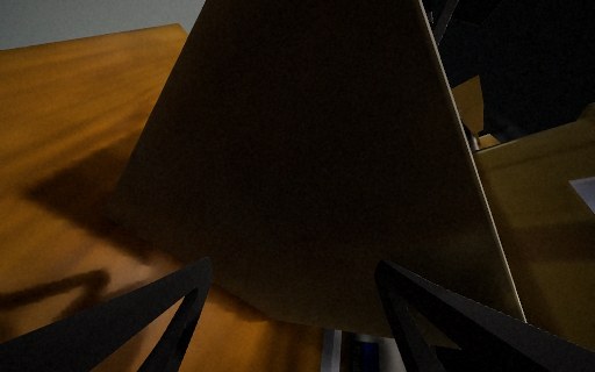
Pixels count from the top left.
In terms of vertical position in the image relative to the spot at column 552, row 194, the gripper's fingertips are further down.
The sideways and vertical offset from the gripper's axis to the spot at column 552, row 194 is 34.4 centimetres to the right and 1.3 centimetres down.
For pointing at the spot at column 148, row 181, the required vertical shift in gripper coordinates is up.
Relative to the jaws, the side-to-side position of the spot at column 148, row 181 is 8.6 centimetres to the left.
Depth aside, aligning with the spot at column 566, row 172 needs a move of 37.1 centimetres to the right and 1.4 centimetres up.
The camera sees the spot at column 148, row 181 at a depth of 10.9 centimetres.
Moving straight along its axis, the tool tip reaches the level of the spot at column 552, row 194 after 15.0 centimetres.
